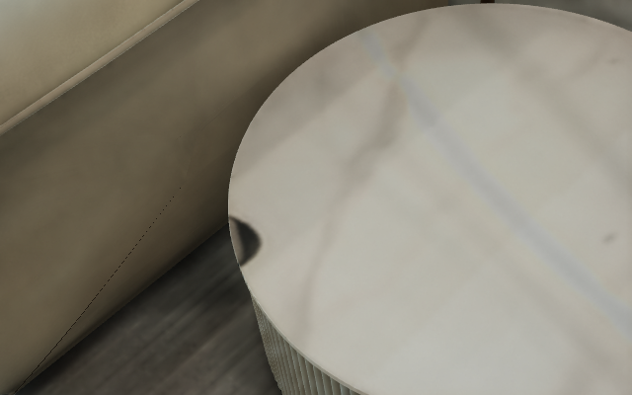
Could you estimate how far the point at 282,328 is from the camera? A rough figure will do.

~112 cm.

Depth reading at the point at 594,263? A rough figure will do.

~114 cm.

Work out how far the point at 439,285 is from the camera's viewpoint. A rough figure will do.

~114 cm.

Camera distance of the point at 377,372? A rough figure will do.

~107 cm.

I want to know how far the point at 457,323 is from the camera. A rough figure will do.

~110 cm.

